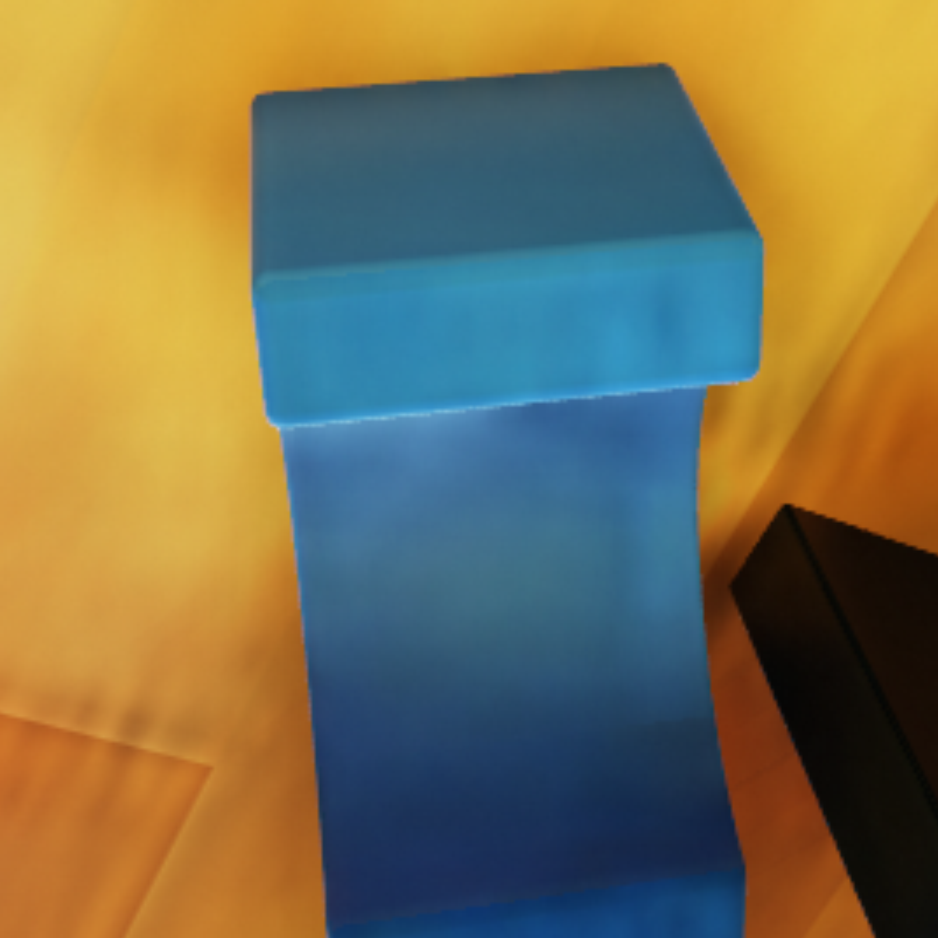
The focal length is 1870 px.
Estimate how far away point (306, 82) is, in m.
0.13
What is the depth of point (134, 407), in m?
0.14
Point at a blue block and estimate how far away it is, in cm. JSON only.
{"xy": [498, 600], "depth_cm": 13.8}
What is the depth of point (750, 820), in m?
0.17
